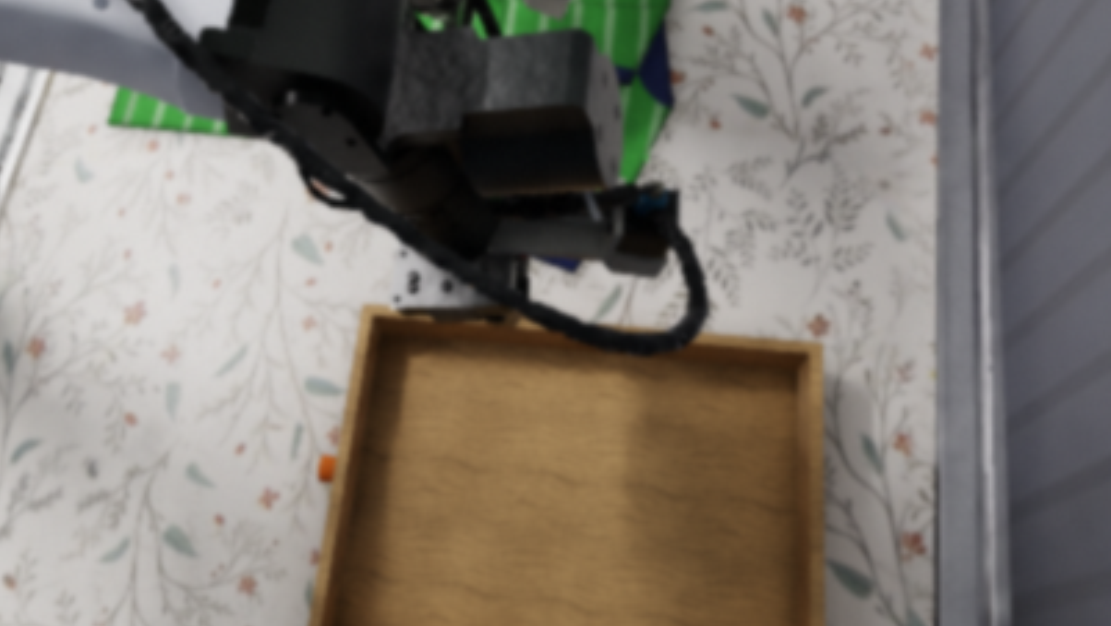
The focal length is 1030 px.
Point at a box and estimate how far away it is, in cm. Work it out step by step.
Location: (677, 594)
Edges: (329, 490), (825, 532)
Apparent span = √((825 - 329)² + (532 - 490)²) = 498 px
Real span ≈ 30.5 cm
Distance = focal length · real span / apparent span = 1030 · 30.5 / 498 = 63.1 cm
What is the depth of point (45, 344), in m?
0.77
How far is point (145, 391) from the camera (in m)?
0.75
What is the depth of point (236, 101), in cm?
36.9
